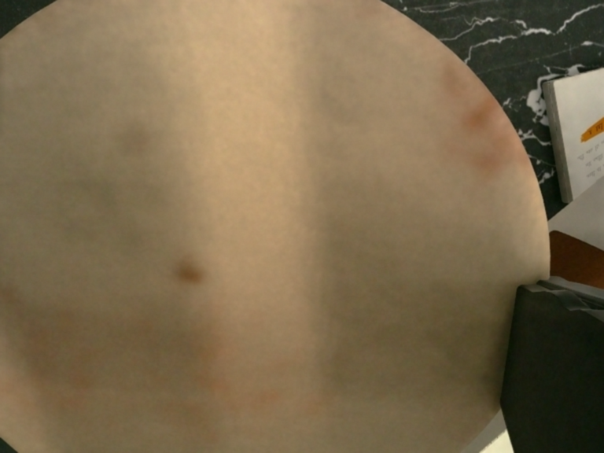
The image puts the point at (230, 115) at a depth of 7.4 centimetres.
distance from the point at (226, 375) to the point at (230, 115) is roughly 3.8 centimetres
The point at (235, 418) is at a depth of 9.3 centimetres.
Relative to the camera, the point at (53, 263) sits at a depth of 8.2 centimetres.
